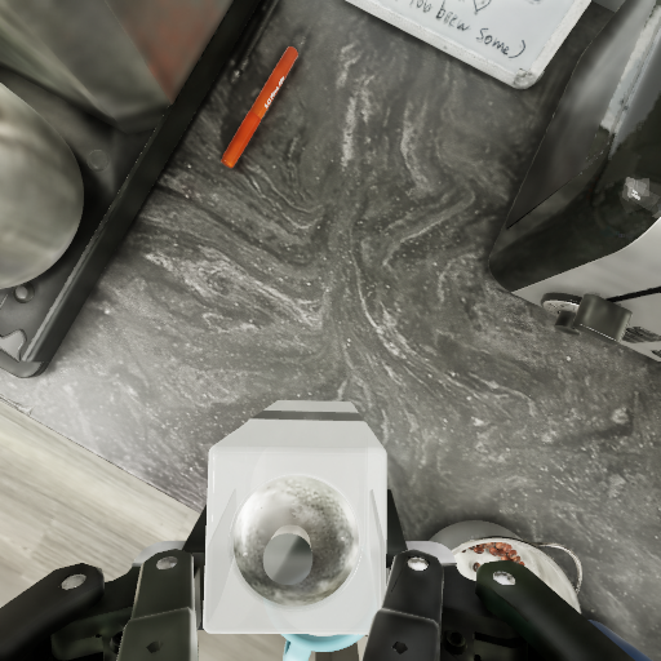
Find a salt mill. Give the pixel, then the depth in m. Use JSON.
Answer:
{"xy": [338, 465], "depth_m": 0.110}

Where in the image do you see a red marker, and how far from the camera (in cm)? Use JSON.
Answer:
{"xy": [283, 66], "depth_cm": 39.4}

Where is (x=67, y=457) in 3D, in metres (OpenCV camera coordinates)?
(-0.748, 0.362, 1.228)

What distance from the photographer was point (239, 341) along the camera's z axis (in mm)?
388

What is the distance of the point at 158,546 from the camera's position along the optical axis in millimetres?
116

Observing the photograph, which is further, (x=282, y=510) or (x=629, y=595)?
(x=629, y=595)

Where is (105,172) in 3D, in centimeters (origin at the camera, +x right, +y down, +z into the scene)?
(-20.0, -14.0, 38.3)

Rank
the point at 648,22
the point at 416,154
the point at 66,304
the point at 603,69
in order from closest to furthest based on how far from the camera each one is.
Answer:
1. the point at 648,22
2. the point at 603,69
3. the point at 66,304
4. the point at 416,154

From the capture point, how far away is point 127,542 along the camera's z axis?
121.0 centimetres

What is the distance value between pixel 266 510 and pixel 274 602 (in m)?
0.023

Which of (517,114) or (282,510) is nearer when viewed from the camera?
(282,510)

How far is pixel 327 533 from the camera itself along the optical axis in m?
0.107

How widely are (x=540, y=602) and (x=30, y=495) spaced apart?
1.498 meters

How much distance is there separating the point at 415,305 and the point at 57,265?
318 millimetres

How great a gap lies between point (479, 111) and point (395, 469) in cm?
33.8

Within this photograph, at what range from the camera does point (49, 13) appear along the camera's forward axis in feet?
0.834

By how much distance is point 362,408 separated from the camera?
383mm

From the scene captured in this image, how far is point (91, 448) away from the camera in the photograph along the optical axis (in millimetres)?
380

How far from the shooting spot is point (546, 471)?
0.379 metres
